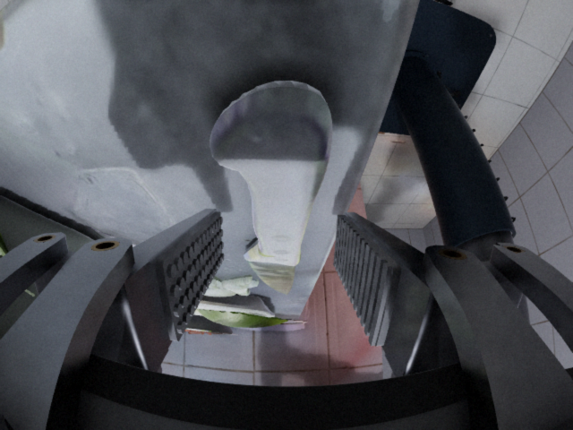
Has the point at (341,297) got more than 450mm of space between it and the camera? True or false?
True
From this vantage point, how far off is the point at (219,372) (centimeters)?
74.0cm
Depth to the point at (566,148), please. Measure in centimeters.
65.7cm
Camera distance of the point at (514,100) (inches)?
33.8in
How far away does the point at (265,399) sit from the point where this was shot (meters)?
0.018m
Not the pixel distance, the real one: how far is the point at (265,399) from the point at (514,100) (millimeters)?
1578mm
